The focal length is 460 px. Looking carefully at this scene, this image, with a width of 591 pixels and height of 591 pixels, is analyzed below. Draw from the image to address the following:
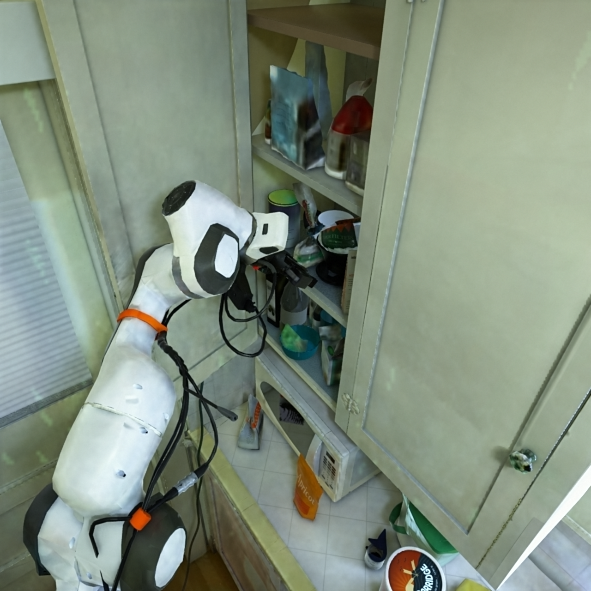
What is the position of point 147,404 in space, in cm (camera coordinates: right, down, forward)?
(-18.5, 13.6, 57.7)

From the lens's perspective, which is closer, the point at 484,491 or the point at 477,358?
the point at 477,358

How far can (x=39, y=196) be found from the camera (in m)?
1.017

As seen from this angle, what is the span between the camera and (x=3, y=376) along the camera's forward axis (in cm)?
114.3

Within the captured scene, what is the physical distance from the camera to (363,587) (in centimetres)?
121.1

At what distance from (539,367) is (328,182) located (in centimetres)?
51.7

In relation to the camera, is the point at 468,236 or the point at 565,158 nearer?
the point at 565,158

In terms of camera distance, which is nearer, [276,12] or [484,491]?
[484,491]

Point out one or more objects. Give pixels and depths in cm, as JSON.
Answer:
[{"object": "orange packet", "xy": [308, 491], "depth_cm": 129.3}, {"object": "blue bag", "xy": [291, 123], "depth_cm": 96.1}]

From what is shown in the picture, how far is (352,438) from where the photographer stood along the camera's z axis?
116.5cm

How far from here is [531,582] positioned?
1.228 meters

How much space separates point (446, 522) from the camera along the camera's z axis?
0.962 m

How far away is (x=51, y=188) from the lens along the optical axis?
1.024m

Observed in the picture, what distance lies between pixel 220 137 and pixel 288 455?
3.310 feet

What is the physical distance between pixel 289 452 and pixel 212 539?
0.831 m

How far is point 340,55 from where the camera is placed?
3.838ft

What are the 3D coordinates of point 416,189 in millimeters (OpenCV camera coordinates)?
(188, -164, 721)

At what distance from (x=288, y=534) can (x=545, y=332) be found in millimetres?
993
